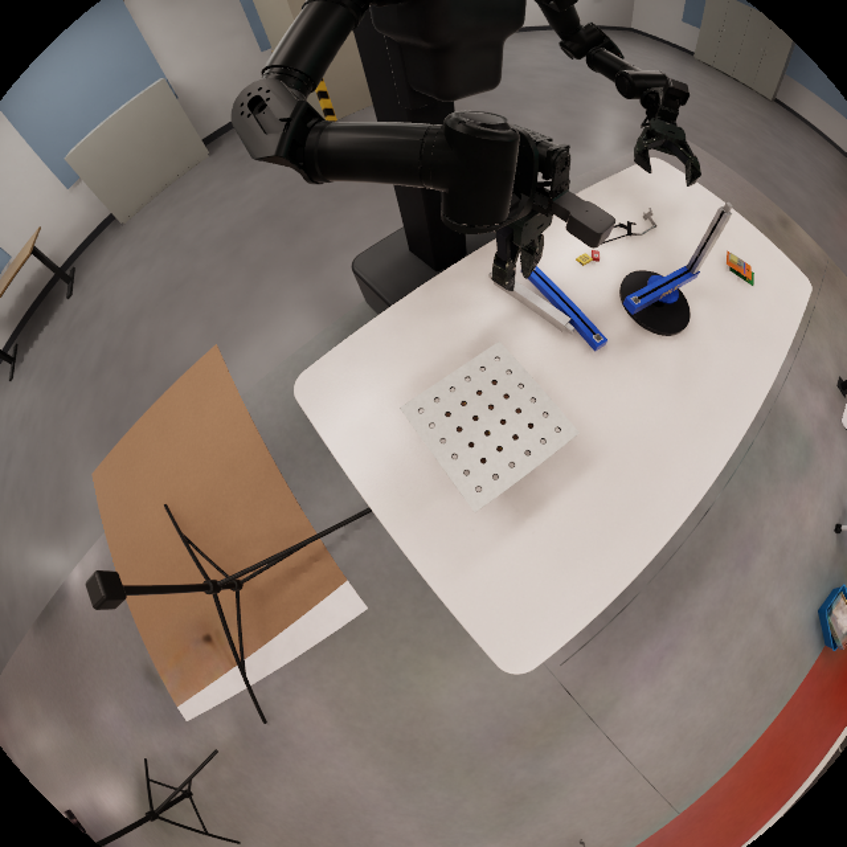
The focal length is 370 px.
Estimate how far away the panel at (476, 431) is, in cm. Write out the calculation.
Actual size ≈ 16.5 cm
Endpoints: (437, 460), (539, 385)
Apparent size = √((539 − 437)² + (460 − 385)²) = 127 px
Depth = focal length × actual size ÷ apparent size = 370 × 16.5 ÷ 127 = 48.1 cm
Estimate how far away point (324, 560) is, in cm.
126.9
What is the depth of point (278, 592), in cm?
124.7
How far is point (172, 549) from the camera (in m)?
1.354
